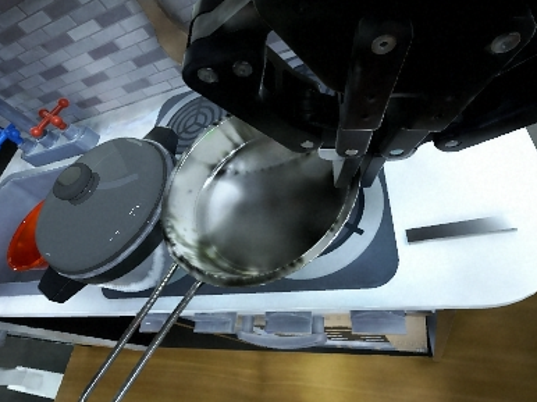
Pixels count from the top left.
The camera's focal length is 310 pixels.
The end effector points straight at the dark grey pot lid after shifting 17 cm to the left and 1 cm down.
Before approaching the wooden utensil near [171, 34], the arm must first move 15 cm to the left and 21 cm up.
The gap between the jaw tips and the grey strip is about 8 cm.
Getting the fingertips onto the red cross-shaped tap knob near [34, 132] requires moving 34 cm to the left, 14 cm up and 16 cm forward.
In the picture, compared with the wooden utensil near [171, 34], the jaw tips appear lower.
